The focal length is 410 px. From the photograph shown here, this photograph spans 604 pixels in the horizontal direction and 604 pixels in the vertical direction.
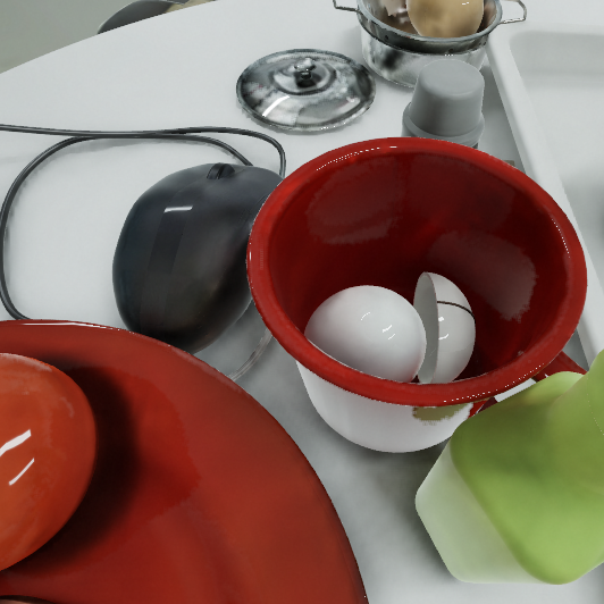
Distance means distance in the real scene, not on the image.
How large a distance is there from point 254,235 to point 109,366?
8.9cm

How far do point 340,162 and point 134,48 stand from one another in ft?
0.905

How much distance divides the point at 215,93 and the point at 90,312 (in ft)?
0.568

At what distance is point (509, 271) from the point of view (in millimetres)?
134

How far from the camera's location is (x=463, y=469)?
0.250 ft

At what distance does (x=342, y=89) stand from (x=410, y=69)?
1.89 inches

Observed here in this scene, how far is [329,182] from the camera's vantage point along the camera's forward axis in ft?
0.442

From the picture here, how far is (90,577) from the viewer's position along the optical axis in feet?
0.479

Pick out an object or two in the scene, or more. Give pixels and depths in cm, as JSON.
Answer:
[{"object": "steel lid", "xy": [315, 75], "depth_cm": 28.3}, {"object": "black computer mouse", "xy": [186, 305], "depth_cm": 17.3}]

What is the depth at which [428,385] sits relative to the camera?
8.8 centimetres

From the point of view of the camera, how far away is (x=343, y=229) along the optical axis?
6.12 inches

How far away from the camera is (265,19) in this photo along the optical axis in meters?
0.348

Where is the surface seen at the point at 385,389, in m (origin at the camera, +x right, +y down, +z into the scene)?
(0.020, 0.020, 0.088)

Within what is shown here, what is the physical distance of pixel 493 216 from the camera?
13.1 cm

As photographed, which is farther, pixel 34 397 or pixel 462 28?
pixel 462 28

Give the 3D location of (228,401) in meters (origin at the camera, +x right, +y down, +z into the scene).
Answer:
(-0.022, 0.036, 0.154)

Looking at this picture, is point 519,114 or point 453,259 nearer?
point 453,259

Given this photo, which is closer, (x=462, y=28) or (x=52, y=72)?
(x=462, y=28)
